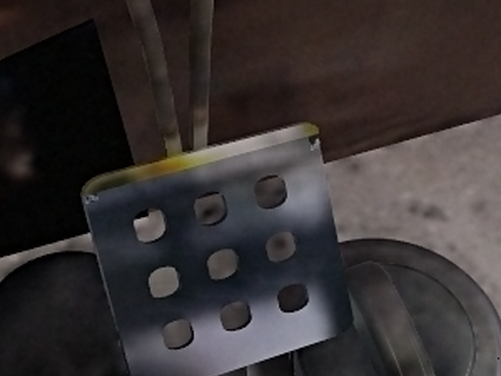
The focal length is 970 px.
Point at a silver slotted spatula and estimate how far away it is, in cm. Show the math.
Position in the image: (172, 198)
Edge pixels: (80, 193), (318, 130)
Size in the image = sqrt((318 - 80)^2 + (193 - 130)^2) = 246 px
True size: about 2.8 cm
Distance from the camera = focal length * true size / size in the image = 970 * 2.8 / 246 = 11.0 cm
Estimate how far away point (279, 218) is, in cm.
12.0
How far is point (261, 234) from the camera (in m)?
0.122
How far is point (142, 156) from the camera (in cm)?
19.9
